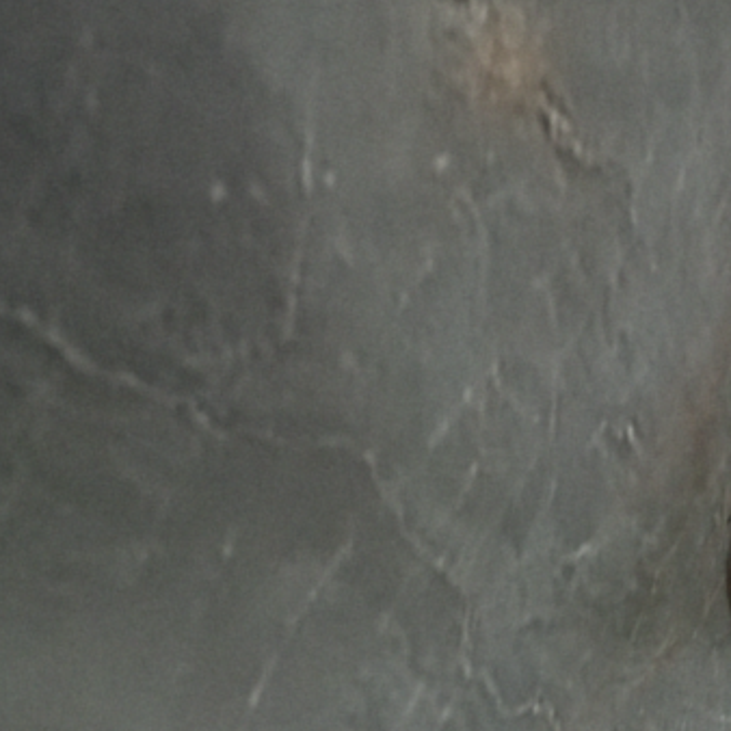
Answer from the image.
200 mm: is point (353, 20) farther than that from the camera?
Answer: no
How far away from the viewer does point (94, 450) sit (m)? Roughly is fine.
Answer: about 0.12 m
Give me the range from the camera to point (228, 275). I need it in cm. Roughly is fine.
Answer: about 13 cm
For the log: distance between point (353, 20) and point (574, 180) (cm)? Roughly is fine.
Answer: about 5 cm
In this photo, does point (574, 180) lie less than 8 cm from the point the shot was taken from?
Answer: no
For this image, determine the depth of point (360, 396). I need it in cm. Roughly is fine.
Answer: about 15 cm
